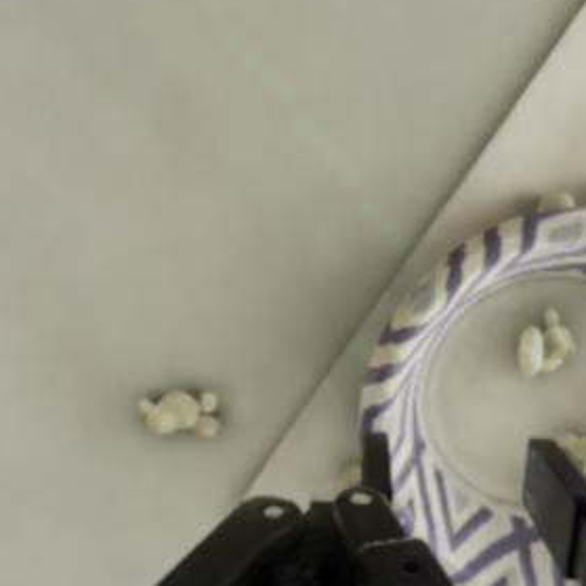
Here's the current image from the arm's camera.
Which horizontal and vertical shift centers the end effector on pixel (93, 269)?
left: 132 millimeters; up: 51 millimeters
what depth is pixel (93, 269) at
217 millimeters
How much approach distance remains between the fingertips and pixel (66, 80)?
60 millimeters
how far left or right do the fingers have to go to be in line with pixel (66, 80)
left: 133 millimeters
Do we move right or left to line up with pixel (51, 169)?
left
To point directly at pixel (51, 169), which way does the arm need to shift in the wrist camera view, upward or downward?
up
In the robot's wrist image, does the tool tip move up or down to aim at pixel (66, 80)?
up
